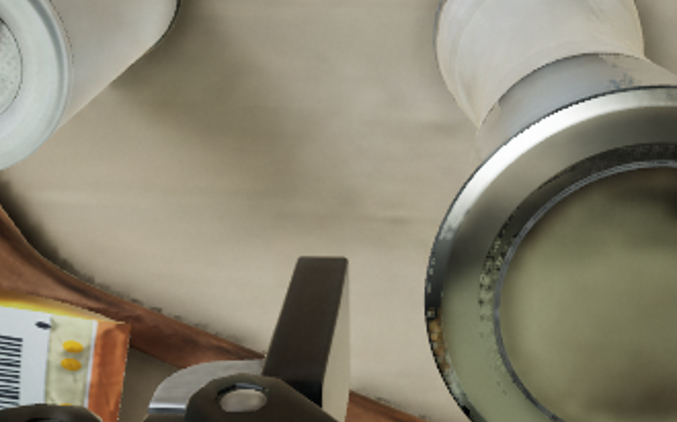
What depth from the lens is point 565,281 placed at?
0.509 ft

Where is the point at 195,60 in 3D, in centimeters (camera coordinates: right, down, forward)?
(-4.4, -4.7, 34.5)

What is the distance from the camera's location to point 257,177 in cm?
35.7

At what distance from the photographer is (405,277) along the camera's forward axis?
36.6 centimetres

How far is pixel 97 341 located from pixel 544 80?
0.19 metres

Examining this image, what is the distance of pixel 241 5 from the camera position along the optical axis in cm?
33.7

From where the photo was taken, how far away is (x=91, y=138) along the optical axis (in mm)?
357

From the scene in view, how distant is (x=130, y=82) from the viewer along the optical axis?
0.35m

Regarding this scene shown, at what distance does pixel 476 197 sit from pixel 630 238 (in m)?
0.02

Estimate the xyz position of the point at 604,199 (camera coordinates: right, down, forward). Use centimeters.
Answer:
(3.7, -0.2, 15.0)

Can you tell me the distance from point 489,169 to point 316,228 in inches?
8.37

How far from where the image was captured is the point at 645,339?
157mm

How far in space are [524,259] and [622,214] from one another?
15 millimetres

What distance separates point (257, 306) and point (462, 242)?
225 millimetres

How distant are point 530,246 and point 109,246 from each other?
24.0 centimetres

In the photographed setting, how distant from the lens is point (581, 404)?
0.532 ft

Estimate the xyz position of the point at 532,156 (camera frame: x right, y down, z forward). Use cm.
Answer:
(2.7, -0.8, 14.9)

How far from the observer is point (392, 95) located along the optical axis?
1.127 feet
